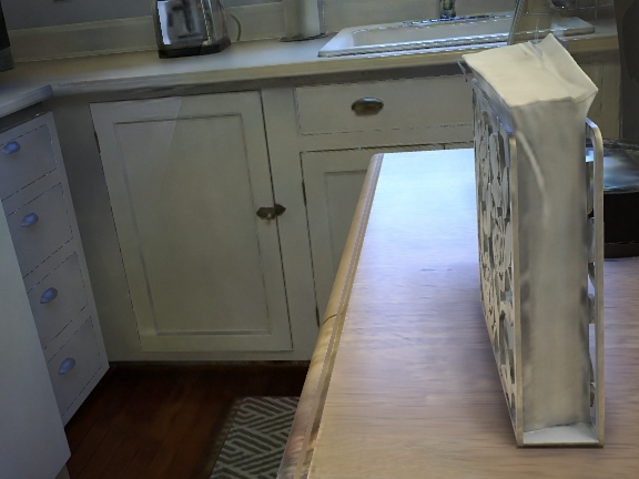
- Tell me how far into the scene the napkin holder at (x=486, y=171) sits, measured from the camera. Report lengths in mm.
- about 410 mm
- Give the depth of the surface at (x=535, y=125) relative to the camera. Report lengths in mm.
- about 317 mm
- the depth at the surface at (x=544, y=469)? Report lengths in mm.
- about 350 mm
- Guess how far the surface at (x=576, y=241) is from the lens. Report lengths in mm.
- about 338 mm
- What's the distance to the surface at (x=437, y=70) from the camera position? Report lengths in mm.
- about 1720 mm
- Depth-wise, the surface at (x=18, y=216) or the surface at (x=437, y=184): which comes first?
- the surface at (x=437, y=184)
- Could you estimate how far the surface at (x=372, y=95) is from the camera? Report lengths in mm.
- about 1764 mm
- How distant is the napkin holder at (x=486, y=171) from the surface at (x=437, y=70)? Report lengths in mm.
- about 1370 mm
